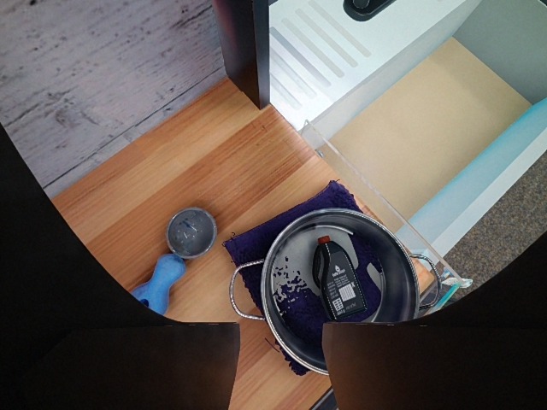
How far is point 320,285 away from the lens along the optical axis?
0.514 feet

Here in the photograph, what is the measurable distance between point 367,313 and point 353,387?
0.366 feet

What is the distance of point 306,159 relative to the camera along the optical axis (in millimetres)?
199

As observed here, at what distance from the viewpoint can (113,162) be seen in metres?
0.193

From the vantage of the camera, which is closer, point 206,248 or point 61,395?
point 61,395

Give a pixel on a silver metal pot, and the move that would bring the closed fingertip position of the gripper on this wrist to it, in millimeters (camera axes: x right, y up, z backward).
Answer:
[402,295], offset (79, -4, -51)

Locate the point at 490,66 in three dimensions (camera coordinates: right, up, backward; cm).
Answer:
(29.9, 19.1, -32.9)

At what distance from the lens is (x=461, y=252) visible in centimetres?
70.6

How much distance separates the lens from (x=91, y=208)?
185 mm

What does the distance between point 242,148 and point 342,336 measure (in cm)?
16.1

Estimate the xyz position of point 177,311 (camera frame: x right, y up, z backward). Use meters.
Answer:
(-0.069, -0.076, -0.171)

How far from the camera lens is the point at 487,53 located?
323mm

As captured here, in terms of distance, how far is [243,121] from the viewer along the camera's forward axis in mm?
205

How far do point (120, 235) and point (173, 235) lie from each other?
45 millimetres

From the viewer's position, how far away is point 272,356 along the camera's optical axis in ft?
0.548

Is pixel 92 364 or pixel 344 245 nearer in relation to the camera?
pixel 92 364

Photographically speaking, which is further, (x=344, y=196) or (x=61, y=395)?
(x=344, y=196)
